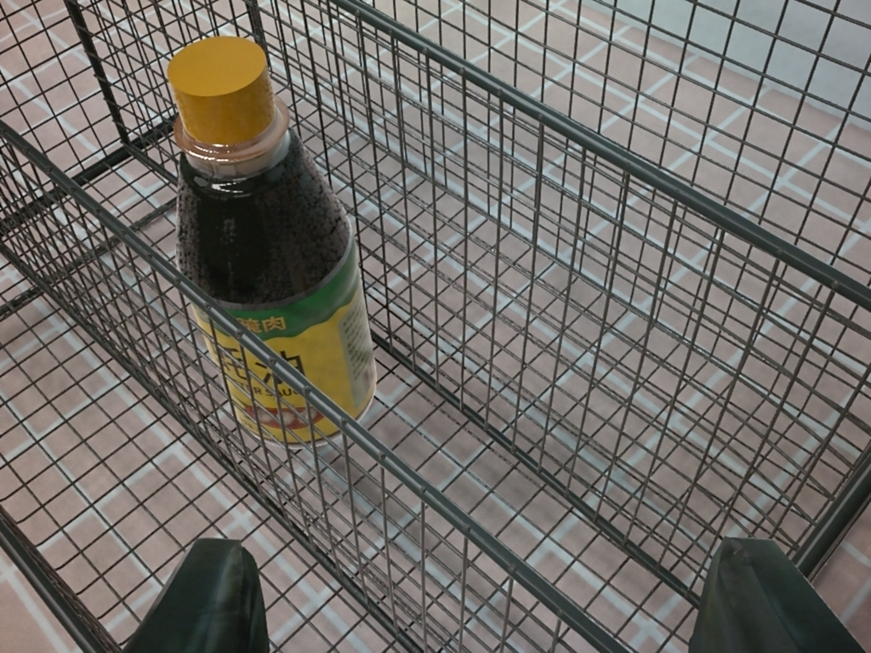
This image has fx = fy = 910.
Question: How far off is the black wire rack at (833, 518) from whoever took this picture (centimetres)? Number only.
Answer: 16.7

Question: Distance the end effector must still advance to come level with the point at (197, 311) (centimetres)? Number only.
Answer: 18.1

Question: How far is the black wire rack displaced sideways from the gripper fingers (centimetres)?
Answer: 6.8 right

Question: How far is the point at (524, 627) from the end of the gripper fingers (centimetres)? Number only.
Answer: 26.0

